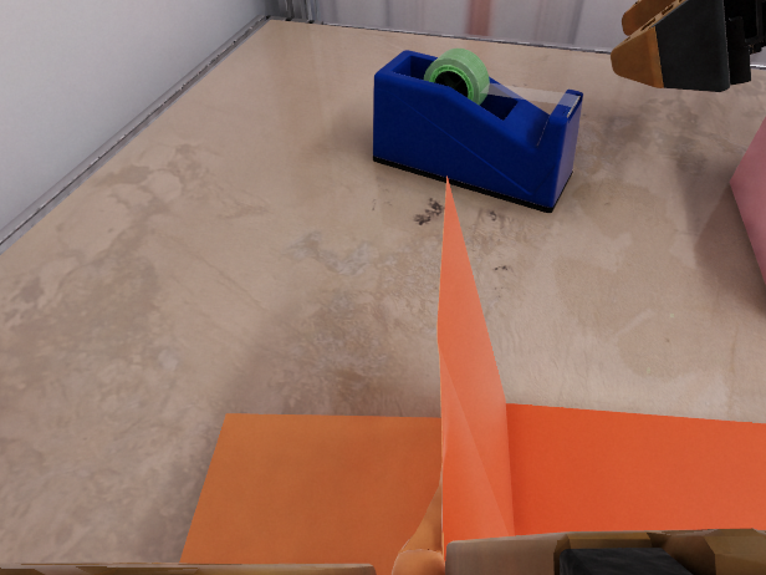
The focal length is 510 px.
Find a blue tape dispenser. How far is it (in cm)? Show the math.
Location: (458, 115)
Edges: (373, 91), (575, 151)
Span in pixels = sqrt((575 - 373)^2 + (151 - 91)^2) = 211 px
True span ≈ 15.2 cm
Depth = focal length * true span / span in pixels = 510 * 15.2 / 211 = 36.7 cm
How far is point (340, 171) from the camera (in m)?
0.403
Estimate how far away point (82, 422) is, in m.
0.257
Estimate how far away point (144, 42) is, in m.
0.492
